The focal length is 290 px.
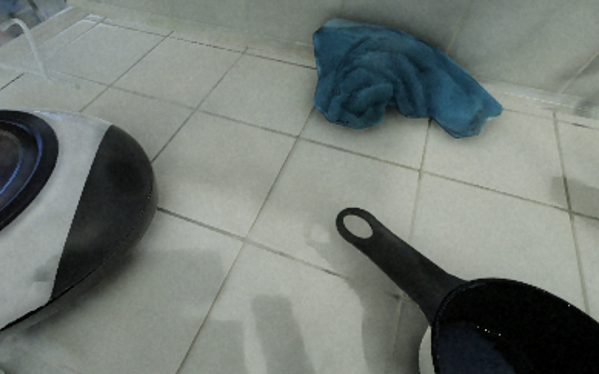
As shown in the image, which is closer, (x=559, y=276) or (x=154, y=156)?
(x=559, y=276)

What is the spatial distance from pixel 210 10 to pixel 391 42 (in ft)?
0.730

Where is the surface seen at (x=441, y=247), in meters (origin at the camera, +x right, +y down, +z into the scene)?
(0.102, 0.044, 0.211)

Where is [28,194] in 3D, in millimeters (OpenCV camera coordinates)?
(-162, 5, 162)

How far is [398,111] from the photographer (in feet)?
0.968

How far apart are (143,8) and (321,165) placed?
0.339 meters

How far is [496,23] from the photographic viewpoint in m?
0.271

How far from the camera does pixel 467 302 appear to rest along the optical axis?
0.536 feet

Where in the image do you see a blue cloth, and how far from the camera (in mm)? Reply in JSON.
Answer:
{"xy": [450, 96], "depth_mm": 274}

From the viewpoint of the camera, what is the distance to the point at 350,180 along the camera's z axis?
24.3cm

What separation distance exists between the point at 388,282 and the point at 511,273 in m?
0.085

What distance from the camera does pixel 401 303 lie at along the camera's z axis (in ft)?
0.613

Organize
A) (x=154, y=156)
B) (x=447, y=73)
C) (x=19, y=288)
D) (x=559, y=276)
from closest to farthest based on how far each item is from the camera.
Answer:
(x=19, y=288) → (x=559, y=276) → (x=154, y=156) → (x=447, y=73)

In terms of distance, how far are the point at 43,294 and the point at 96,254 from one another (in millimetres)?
33

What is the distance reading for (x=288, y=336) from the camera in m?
0.172

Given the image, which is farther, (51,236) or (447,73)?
(447,73)

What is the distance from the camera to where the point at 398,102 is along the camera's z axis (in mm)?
283

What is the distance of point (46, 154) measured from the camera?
0.181 metres
